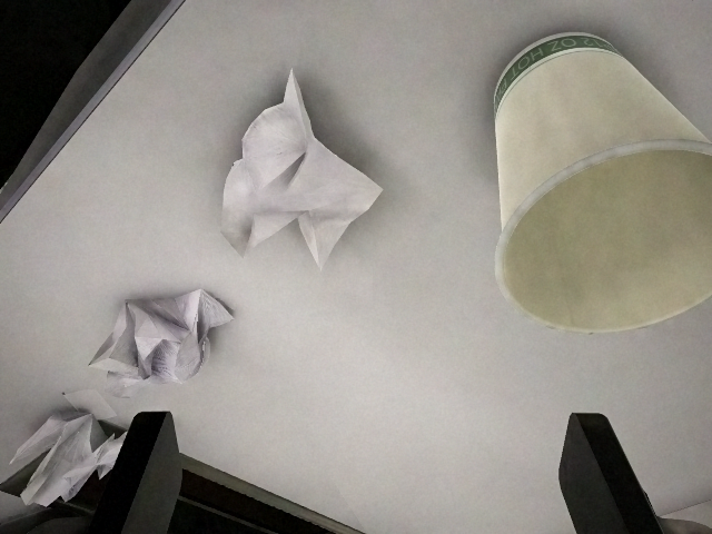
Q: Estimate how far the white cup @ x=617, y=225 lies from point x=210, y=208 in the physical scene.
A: 20.1 cm.
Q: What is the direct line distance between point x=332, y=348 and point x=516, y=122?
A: 22.5 cm.
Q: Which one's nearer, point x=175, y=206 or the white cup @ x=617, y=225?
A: The white cup @ x=617, y=225.
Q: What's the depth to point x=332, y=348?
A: 42.7 cm.
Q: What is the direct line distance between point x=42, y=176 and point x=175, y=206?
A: 6.6 cm.
